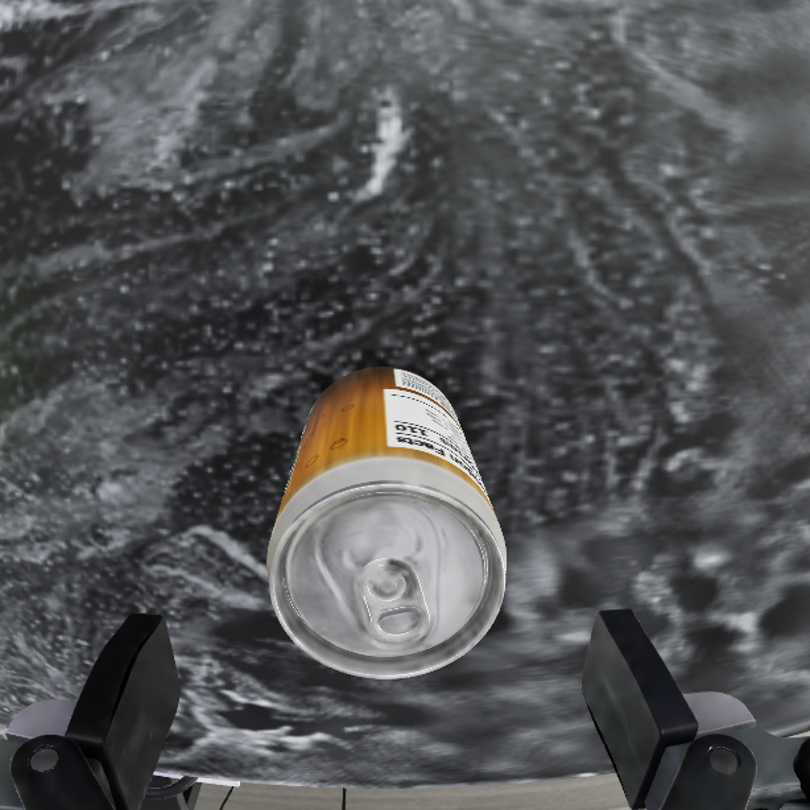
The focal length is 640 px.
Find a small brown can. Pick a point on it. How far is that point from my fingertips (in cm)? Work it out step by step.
Where the fingertips would meet: at (381, 628), depth: about 13.3 cm
Small brown can: at (412, 521), depth: about 13.9 cm
Ahead = object depth - fingertip depth = 13.9 - 13.3 = 0.6 cm
Right of the fingertips: about 0.7 cm
Down from the fingertips: about -2.3 cm
Distance = sqrt(ahead^2 + right^2 + down^2) = sqrt(0.6^2 + 0.7^2 + (-2.3)^2) = 2.5 cm
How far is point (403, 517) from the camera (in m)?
0.138
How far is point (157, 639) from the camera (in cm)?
11.2
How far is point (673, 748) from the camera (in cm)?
8.2
